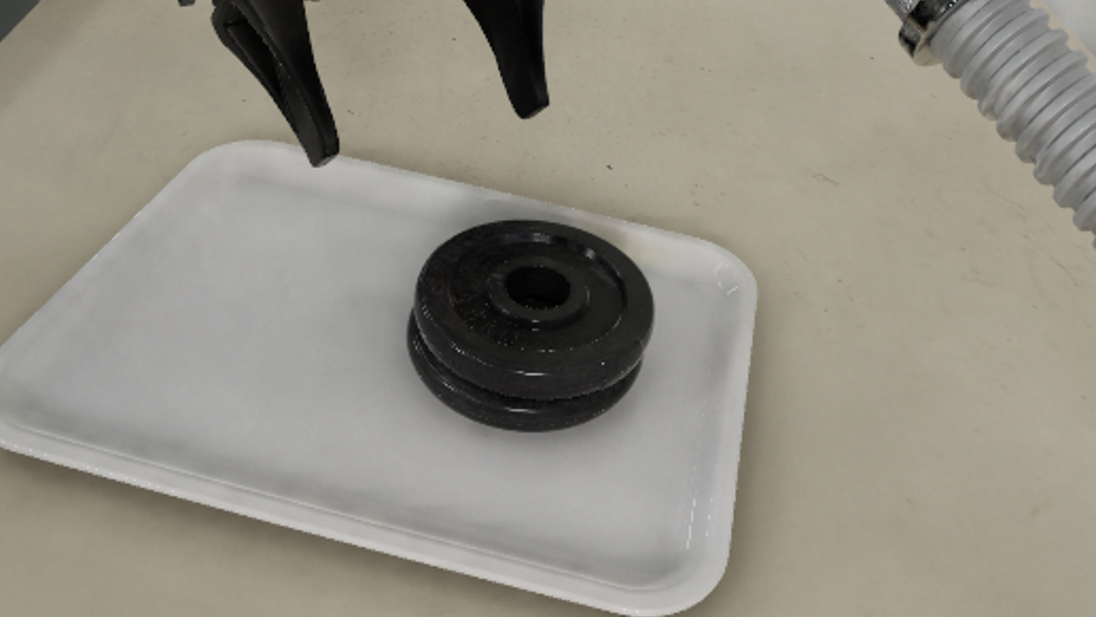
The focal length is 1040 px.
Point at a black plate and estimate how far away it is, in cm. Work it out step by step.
Pixel: (516, 255)
Edges: (413, 308), (654, 308)
Size in pixels = 654 − 413 = 241 px
Actual size ≈ 9.2 cm
Depth = focal length × actual size ÷ size in pixels = 1040 × 9.2 ÷ 241 = 39.7 cm
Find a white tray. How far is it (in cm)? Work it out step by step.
Pixel: (172, 357)
Edges: (74, 275), (739, 446)
Size in pixels = √((739 − 74)² + (446 − 275)²) = 687 px
Actual size ≈ 26.4 cm
Depth = focal length × actual size ÷ size in pixels = 1040 × 26.4 ÷ 687 = 40.0 cm
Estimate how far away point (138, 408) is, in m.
0.369
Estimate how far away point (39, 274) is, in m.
0.425
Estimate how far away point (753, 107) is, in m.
0.627
